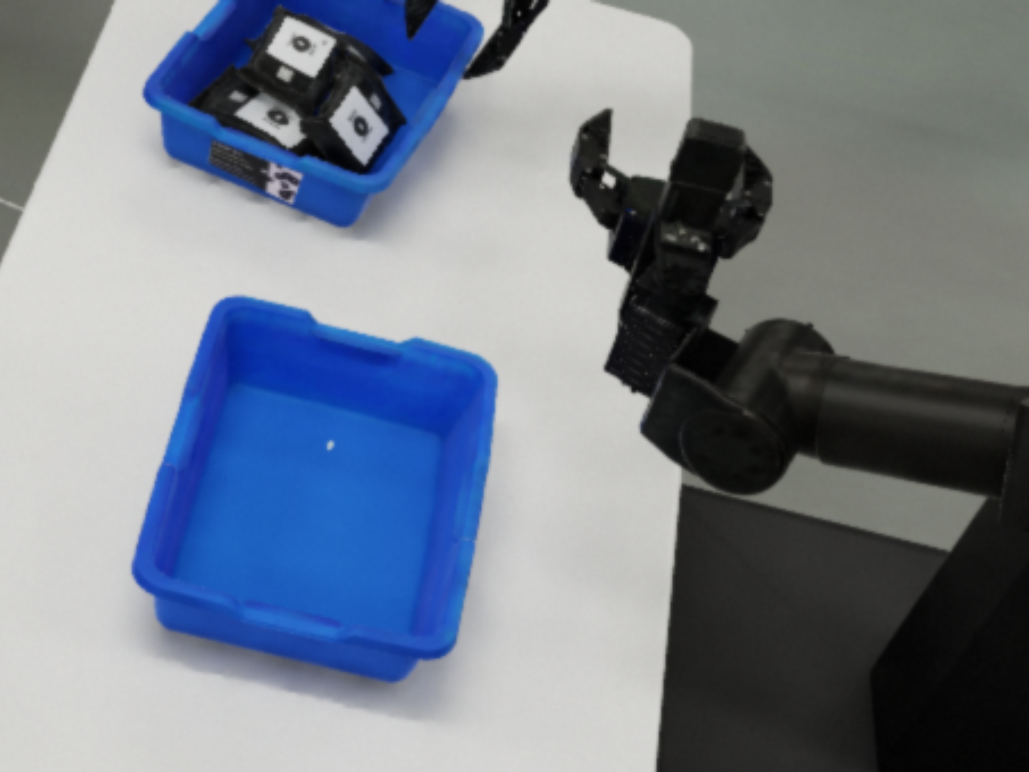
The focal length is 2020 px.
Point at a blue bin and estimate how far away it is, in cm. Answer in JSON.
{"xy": [287, 509], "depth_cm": 159.2}
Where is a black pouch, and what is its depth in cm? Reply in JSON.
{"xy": [355, 123], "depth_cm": 188.3}
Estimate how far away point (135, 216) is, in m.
1.794
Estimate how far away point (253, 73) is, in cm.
188.7
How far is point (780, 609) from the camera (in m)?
2.125
